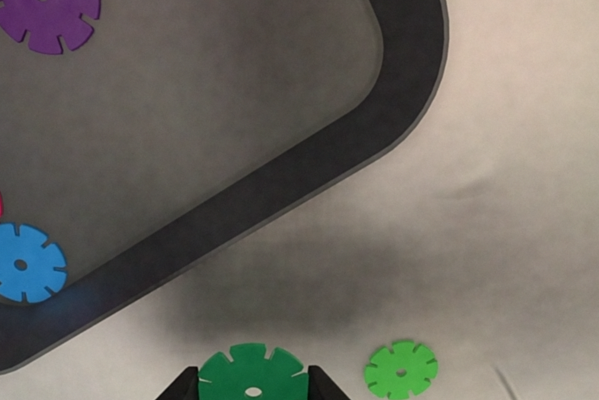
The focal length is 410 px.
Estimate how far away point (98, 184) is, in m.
0.143
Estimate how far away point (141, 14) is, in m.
0.122
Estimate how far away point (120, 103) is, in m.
0.132
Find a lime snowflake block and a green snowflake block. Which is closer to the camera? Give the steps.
Lime snowflake block: pixel (408, 362), depth ≈ 18.0 cm
Green snowflake block: pixel (280, 394), depth ≈ 11.4 cm
Depths: 11.4 < 18.0
Answer: green snowflake block
